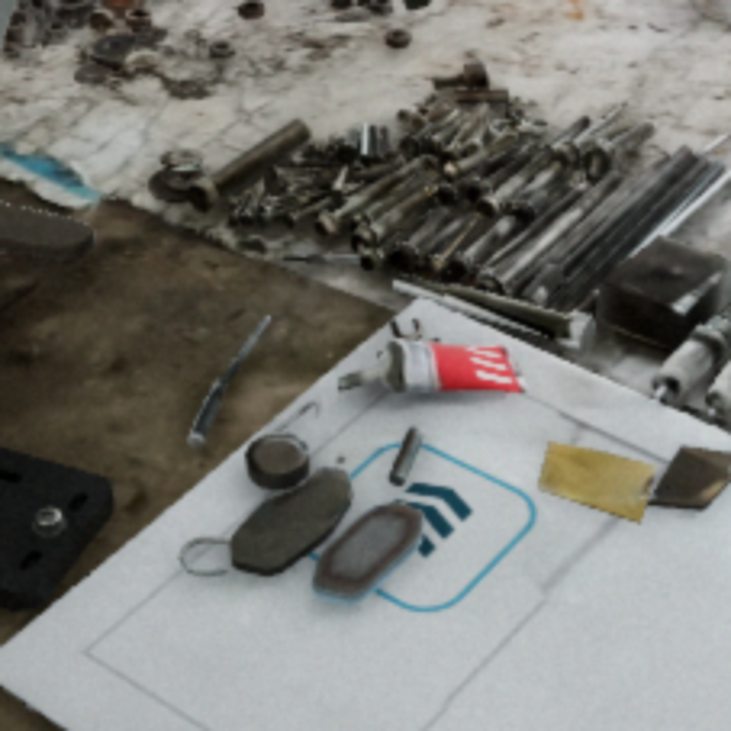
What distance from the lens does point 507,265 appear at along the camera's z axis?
0.82 metres

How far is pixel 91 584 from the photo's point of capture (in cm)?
67.7

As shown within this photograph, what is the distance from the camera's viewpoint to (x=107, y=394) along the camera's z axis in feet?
2.54

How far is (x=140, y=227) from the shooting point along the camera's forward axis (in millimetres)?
874

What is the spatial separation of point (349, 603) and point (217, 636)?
0.164ft

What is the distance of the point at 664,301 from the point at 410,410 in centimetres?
12.5

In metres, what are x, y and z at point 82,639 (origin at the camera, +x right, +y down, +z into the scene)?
(-0.104, 0.101, 0.655)

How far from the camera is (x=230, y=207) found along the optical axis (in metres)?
0.88

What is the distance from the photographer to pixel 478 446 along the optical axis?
725 mm

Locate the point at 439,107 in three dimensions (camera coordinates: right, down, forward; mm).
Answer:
(39, -134, 941)

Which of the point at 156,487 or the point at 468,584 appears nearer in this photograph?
the point at 468,584

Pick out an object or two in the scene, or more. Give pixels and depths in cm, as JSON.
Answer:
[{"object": "dark square block", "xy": [655, 284], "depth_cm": 78.7}, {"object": "thick long bolt", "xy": [227, 181], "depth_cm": 88.1}]

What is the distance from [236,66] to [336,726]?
0.48 m

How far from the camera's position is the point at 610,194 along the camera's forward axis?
0.89 m

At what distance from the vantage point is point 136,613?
66.4 cm

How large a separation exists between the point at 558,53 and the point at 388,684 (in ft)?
1.55
